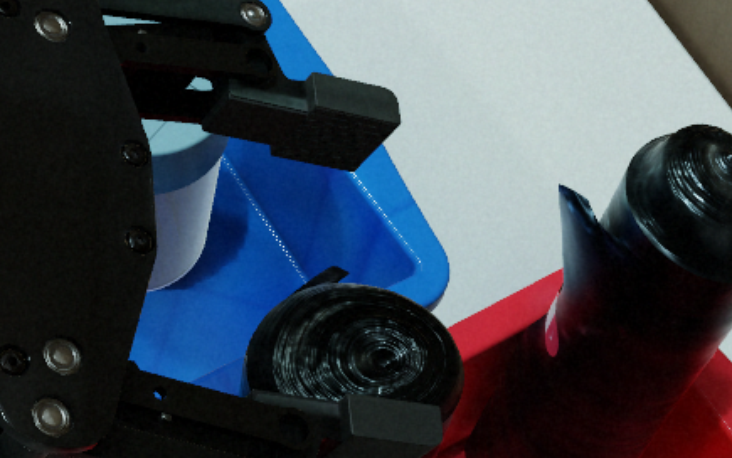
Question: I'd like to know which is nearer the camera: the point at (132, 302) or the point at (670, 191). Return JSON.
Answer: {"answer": "point at (132, 302)"}

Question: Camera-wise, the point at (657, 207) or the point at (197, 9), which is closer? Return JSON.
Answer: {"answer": "point at (197, 9)"}

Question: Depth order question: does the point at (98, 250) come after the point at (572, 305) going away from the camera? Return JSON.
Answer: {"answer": false}

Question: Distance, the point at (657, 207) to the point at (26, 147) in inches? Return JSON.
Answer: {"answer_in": 6.4}

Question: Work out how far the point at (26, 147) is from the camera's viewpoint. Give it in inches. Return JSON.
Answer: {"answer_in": 11.0}

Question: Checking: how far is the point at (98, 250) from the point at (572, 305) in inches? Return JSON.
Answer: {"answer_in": 7.2}

